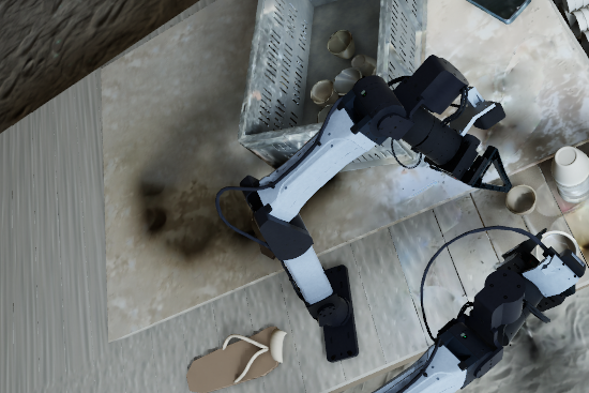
Teleop here, how wide is the sandal @ (222, 365) so I can set the jaws in centimetres? Number only.
11

What's the camera depth reading for the sandal @ (222, 365) in centimetres? Number only.
140

